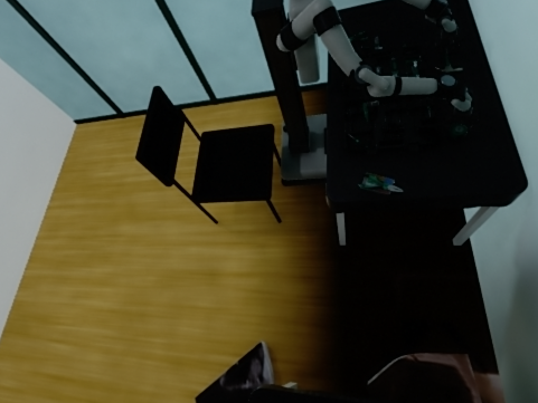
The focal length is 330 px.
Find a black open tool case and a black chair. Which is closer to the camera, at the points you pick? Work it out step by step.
Black open tool case: at (407, 105), depth ≈ 142.1 cm
Black chair: at (220, 166), depth ≈ 193.6 cm
Compare the depths: 142.1 < 193.6
Closer: black open tool case
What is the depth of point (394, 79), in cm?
113.0
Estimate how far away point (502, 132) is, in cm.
126.6
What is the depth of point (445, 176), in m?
1.261
